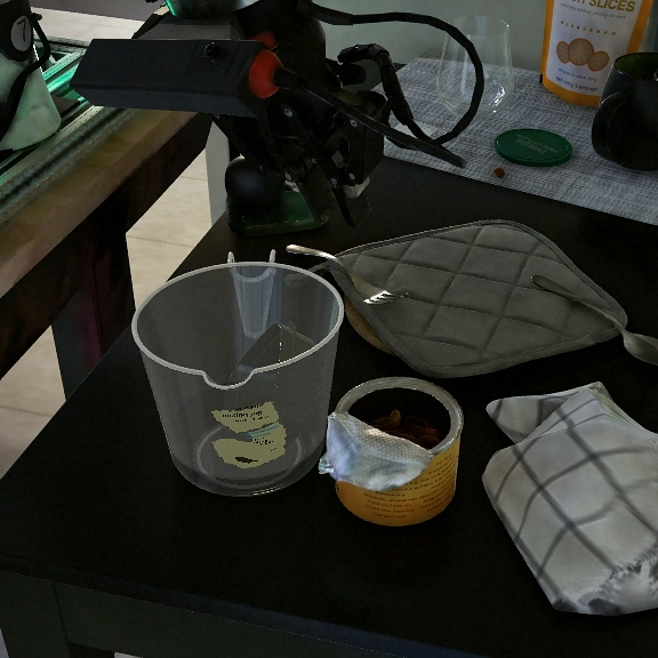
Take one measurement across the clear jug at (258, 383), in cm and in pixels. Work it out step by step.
True size: about 16.1 cm
Endpoints: (220, 264), (291, 485)
Apparent size = sqrt((291 - 220)^2 + (485 - 264)^2) = 232 px
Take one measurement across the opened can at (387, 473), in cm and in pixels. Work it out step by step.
True size: about 10.5 cm
Endpoints: (381, 527), (399, 376)
Apparent size = sqrt((399 - 381)^2 + (527 - 376)^2) = 152 px
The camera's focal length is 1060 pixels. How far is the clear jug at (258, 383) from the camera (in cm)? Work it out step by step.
Depth = focal length * true size / apparent size = 1060 * 16.1 / 232 = 73.6 cm
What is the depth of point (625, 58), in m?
1.15
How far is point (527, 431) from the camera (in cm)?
77.2
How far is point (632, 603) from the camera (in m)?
0.65
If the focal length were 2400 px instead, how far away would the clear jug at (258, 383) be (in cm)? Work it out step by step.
Depth = focal length * true size / apparent size = 2400 * 16.1 / 232 = 166.6 cm
